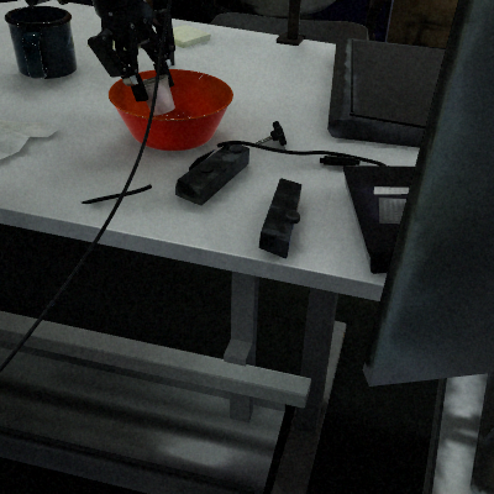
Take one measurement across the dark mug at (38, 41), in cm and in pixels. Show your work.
Real span ≈ 9.4 cm
Edges: (13, 45), (72, 38)
Apparent span = √((72 − 13)² + (45 − 38)²) = 59 px
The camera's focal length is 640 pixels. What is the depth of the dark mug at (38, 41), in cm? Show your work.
Depth = focal length × real span ÷ apparent span = 640 × 9.4 ÷ 59 = 102.0 cm
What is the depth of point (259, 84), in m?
1.143
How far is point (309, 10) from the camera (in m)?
2.208
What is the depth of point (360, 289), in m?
0.732
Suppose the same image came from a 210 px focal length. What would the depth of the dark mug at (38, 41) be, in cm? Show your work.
Depth = focal length × real span ÷ apparent span = 210 × 9.4 ÷ 59 = 33.5 cm
